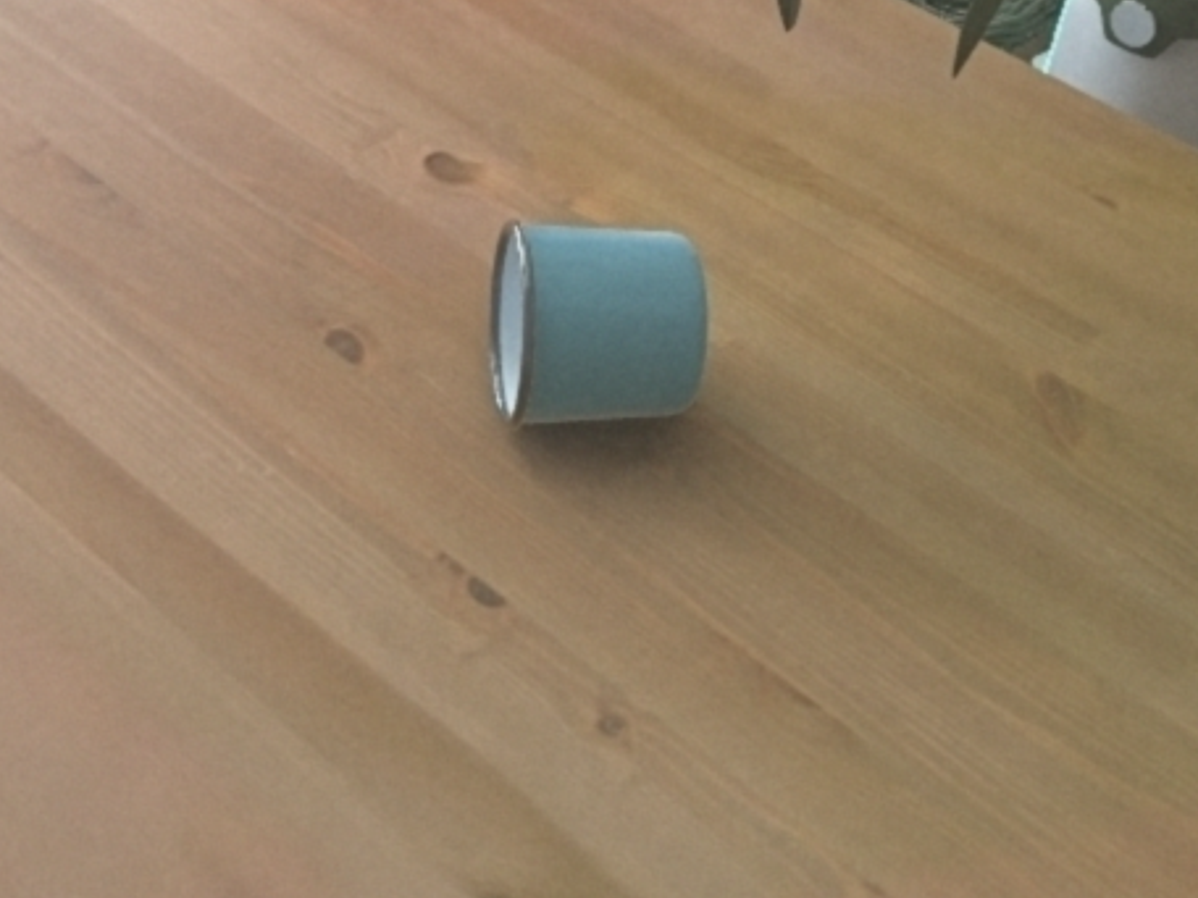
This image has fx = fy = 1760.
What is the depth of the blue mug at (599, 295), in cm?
75.0
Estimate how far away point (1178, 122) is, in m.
1.273
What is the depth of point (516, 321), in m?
0.789
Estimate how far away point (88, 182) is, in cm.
85.2
